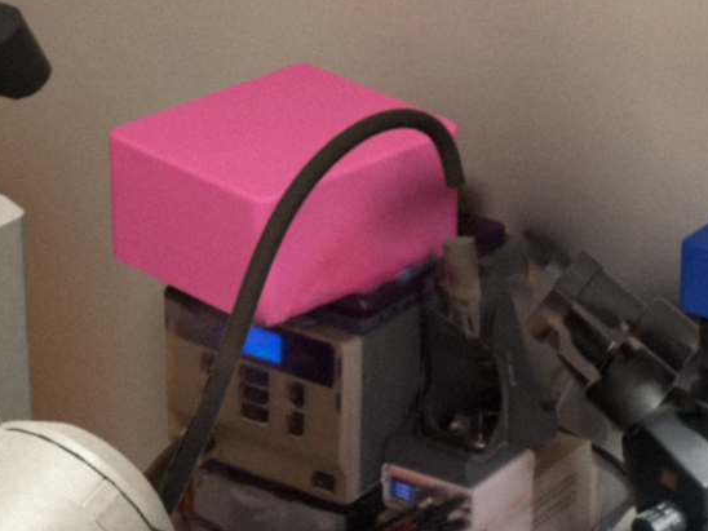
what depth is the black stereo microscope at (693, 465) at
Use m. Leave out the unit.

2.55

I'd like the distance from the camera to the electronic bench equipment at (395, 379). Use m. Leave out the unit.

2.79

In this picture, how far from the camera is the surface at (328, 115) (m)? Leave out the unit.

2.81

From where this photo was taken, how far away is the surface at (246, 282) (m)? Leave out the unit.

2.54

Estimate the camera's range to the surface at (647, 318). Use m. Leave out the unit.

2.61

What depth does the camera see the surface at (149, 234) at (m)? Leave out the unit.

2.78

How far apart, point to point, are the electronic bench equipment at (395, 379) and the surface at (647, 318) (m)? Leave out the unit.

0.26

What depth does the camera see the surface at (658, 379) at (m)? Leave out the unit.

2.57

